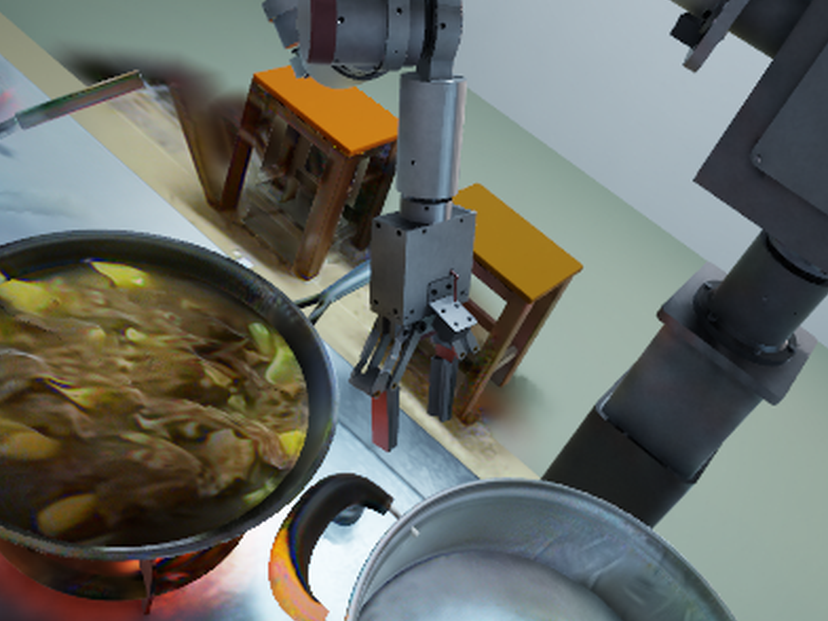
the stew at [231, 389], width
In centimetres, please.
The real width of the stew at [231, 389] is roughly 6.7 cm.

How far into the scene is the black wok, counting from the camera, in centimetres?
Looking through the camera, the black wok is about 77.2 cm away.

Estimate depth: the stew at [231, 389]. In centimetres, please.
The z-distance from the camera to the stew at [231, 389] is 71.3 cm.

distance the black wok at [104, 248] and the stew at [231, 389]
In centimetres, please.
Between the black wok at [104, 248] and the stew at [231, 389], the distance is 19.3 cm.

